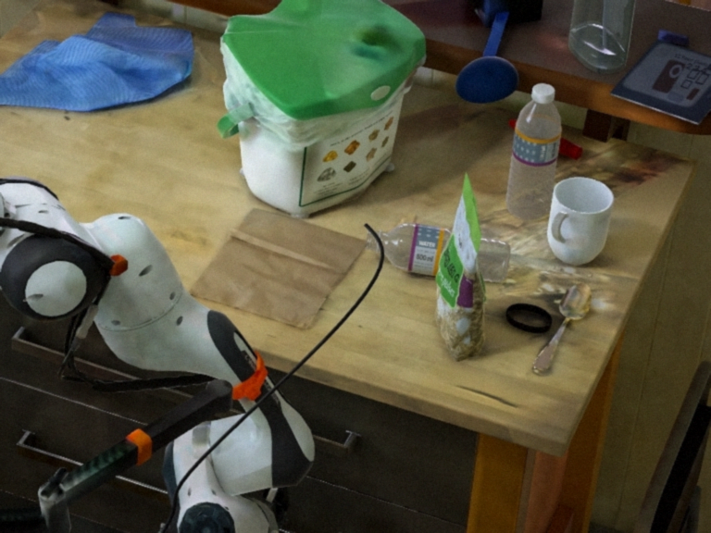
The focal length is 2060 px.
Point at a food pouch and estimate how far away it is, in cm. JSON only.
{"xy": [466, 234], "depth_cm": 252.4}
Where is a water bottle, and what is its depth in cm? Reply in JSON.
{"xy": [541, 130], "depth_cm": 275.0}
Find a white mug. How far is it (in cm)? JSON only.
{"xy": [571, 203], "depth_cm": 278.6}
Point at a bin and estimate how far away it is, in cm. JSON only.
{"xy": [333, 124], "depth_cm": 271.3}
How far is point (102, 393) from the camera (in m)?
2.802
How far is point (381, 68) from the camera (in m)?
2.726
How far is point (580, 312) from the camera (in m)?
2.689
